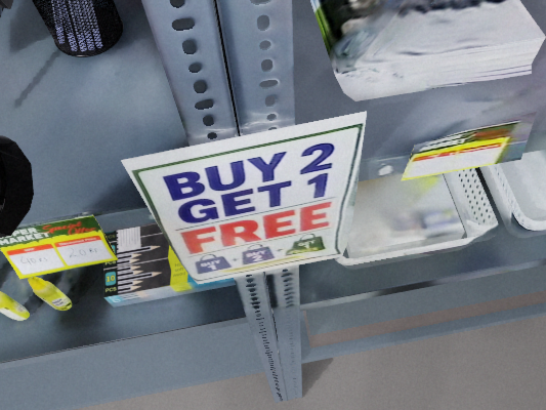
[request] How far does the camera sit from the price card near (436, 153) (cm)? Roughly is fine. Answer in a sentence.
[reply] The range from the camera to the price card near (436, 153) is 51 centimetres.
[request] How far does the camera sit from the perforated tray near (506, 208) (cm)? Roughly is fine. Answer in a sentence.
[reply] The range from the camera to the perforated tray near (506, 208) is 89 centimetres.
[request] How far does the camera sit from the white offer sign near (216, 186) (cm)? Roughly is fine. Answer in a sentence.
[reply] The range from the camera to the white offer sign near (216, 186) is 49 centimetres.
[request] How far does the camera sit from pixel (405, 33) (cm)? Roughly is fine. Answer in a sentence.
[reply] The range from the camera to pixel (405, 33) is 53 centimetres.
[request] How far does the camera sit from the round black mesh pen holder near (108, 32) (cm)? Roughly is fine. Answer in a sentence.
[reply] The range from the camera to the round black mesh pen holder near (108, 32) is 62 centimetres.
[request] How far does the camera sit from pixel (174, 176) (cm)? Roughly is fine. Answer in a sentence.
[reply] The range from the camera to pixel (174, 176) is 47 centimetres.
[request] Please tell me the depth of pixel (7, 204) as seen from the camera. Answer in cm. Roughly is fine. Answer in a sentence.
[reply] The camera sees pixel (7, 204) at a depth of 32 centimetres.
